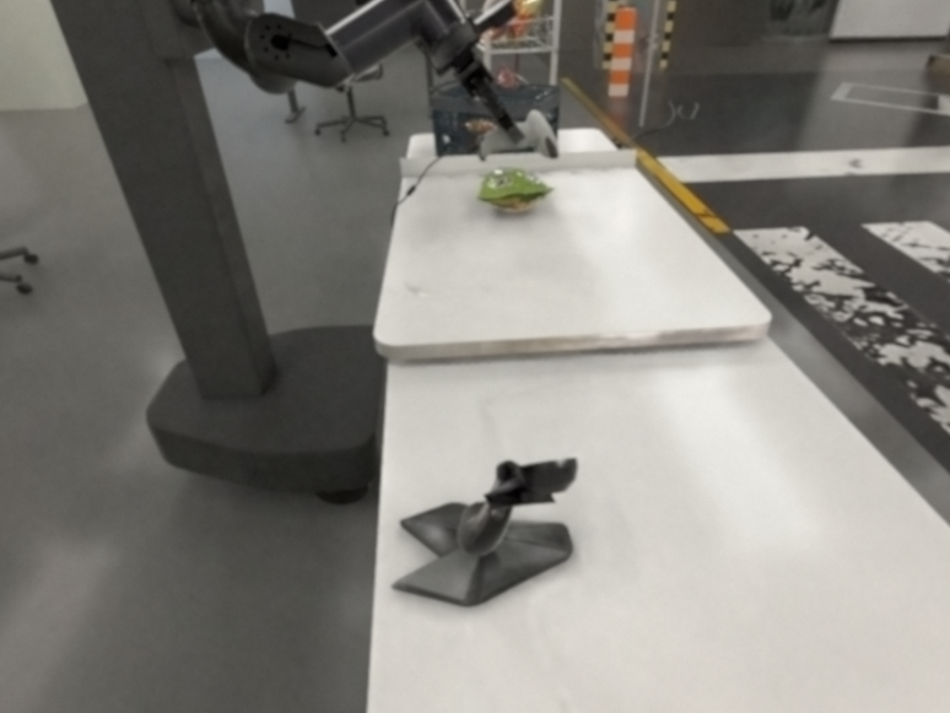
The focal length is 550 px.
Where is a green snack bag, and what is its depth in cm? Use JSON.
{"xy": [508, 185], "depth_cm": 111.9}
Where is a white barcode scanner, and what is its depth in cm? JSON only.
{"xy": [487, 141], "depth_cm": 109.6}
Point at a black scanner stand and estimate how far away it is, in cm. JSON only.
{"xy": [464, 541], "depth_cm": 49.4}
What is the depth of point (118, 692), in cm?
112.6
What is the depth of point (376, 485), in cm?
156.5
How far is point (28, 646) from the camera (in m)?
1.21
